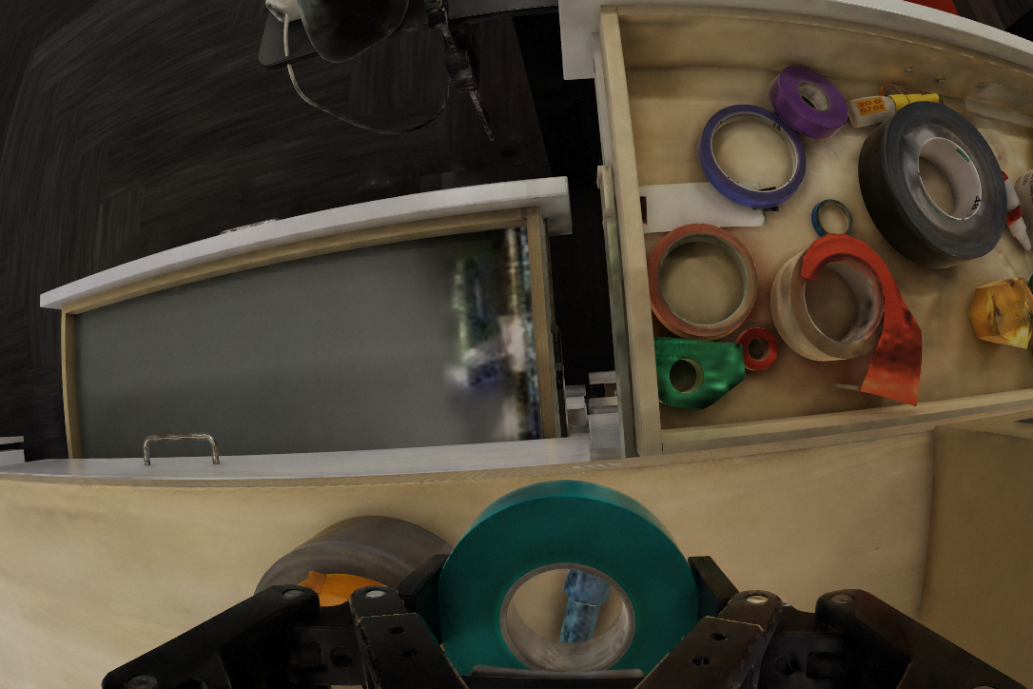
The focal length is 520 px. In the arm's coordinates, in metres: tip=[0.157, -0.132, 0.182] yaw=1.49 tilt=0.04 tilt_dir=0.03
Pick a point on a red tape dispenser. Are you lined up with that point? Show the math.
Red tape dispenser: pixel (885, 374)
Where the gripper would land: (576, 500)
Error right in the picture ≈ 0.236 m
Error up in the picture ≈ 0.064 m
Picture right, in the arm's axes = (cos(yaw), sin(yaw)) = (cos(1.49), sin(1.49)) = (0.081, 0.997)
Picture up, in the arm's axes = (-sin(yaw), cos(yaw)) = (-0.997, 0.081)
Move = error right · picture right + error up · picture up = 0.236 · (0.081, 0.997) + 0.064 · (-0.997, 0.081) = (-0.045, 0.240) m
Target = tip + move = (0.157, -0.132) + (-0.045, 0.240) = (0.112, 0.108) m
Length of the move = √((-0.045)² + 0.240²) = 0.244 m
Lined up (within 0.02 m)? 0.244 ≥ 0.02, so no
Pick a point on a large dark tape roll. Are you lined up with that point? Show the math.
Large dark tape roll: pixel (896, 150)
Where the gripper would land: (576, 500)
Error right in the picture ≈ 0.267 m
Error up in the picture ≈ 0.254 m
Picture right, in the arm's axes = (cos(yaw), sin(yaw)) = (cos(1.49), sin(1.49)) = (0.081, 0.997)
Picture up, in the arm's axes = (-sin(yaw), cos(yaw)) = (-0.997, 0.081)
Move = error right · picture right + error up · picture up = 0.267 · (0.081, 0.997) + 0.254 · (-0.997, 0.081) = (-0.232, 0.287) m
Target = tip + move = (0.157, -0.132) + (-0.232, 0.287) = (-0.075, 0.155) m
Length of the move = √((-0.232)² + 0.287²) = 0.369 m
Lined up (within 0.02 m)? 0.369 ≥ 0.02, so no
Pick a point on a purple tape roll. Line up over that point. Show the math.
Purple tape roll: pixel (824, 95)
Where the gripper would land: (576, 500)
Error right in the picture ≈ 0.218 m
Error up in the picture ≈ 0.315 m
Picture right, in the arm's axes = (cos(yaw), sin(yaw)) = (cos(1.49), sin(1.49)) = (0.081, 0.997)
Picture up, in the arm's axes = (-sin(yaw), cos(yaw)) = (-0.997, 0.081)
Move = error right · picture right + error up · picture up = 0.218 · (0.081, 0.997) + 0.315 · (-0.997, 0.081) = (-0.296, 0.243) m
Target = tip + move = (0.157, -0.132) + (-0.296, 0.243) = (-0.139, 0.111) m
Length of the move = √((-0.296)² + 0.243²) = 0.383 m
Lined up before moving (within 0.02 m)? 0.383 ≥ 0.02, so no
